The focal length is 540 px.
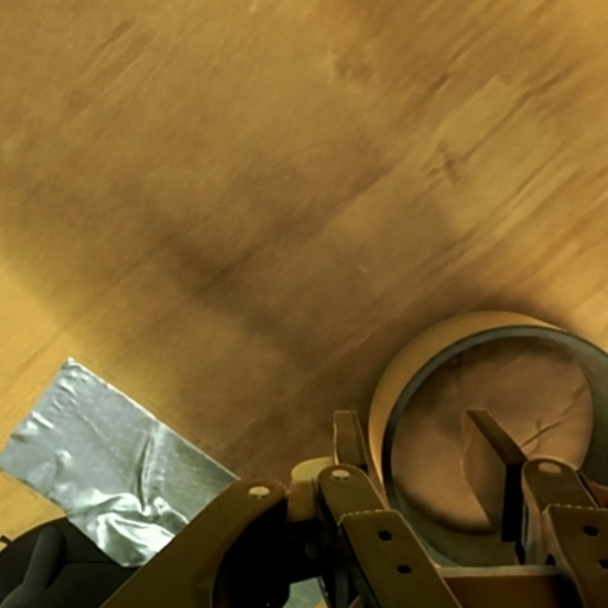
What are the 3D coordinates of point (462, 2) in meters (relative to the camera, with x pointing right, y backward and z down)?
(0.048, -0.171, -0.091)

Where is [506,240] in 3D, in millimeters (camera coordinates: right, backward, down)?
(66, -179, -21)

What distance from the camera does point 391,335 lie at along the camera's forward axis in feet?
0.601

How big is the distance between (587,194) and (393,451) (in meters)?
0.107

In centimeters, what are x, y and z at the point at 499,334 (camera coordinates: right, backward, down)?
(5.7, -15.7, 0.9)

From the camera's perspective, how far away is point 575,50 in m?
0.172

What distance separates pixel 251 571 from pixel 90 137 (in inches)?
5.48

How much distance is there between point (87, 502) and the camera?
0.189m

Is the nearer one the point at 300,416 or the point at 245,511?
the point at 245,511

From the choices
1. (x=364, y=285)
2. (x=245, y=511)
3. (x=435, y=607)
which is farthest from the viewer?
(x=364, y=285)

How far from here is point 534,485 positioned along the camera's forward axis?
115 mm

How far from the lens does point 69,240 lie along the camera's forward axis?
0.179 metres

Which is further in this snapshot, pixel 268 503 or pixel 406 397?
pixel 406 397

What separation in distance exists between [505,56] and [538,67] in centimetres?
1.1

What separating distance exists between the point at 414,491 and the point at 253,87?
0.146 m

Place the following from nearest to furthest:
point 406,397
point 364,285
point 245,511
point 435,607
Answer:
point 435,607 < point 245,511 < point 406,397 < point 364,285

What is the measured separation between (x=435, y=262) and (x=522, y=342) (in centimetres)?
4.1

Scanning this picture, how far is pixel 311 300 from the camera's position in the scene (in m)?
0.182

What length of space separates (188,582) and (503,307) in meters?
0.135

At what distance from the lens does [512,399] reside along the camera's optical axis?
186 mm

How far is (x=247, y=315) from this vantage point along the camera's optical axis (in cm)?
18.2

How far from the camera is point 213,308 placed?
182 millimetres

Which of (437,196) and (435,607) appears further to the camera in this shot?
(437,196)
